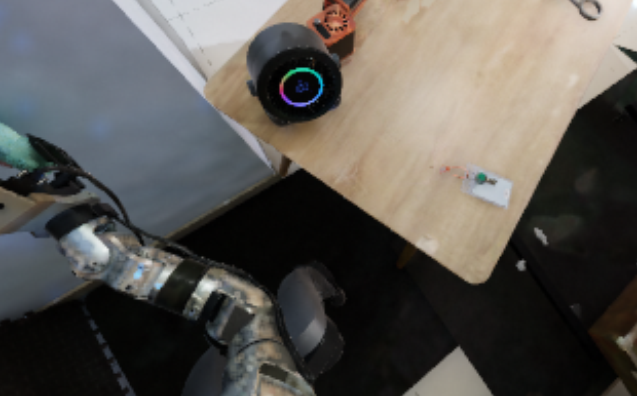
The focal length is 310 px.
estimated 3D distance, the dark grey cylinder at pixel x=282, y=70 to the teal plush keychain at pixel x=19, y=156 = 34 cm
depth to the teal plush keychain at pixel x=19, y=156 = 49 cm
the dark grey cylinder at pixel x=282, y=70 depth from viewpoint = 50 cm
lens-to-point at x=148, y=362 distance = 139 cm
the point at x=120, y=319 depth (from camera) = 143 cm
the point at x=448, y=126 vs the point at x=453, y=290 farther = the point at x=453, y=290
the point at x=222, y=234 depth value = 142 cm
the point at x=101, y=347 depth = 141 cm
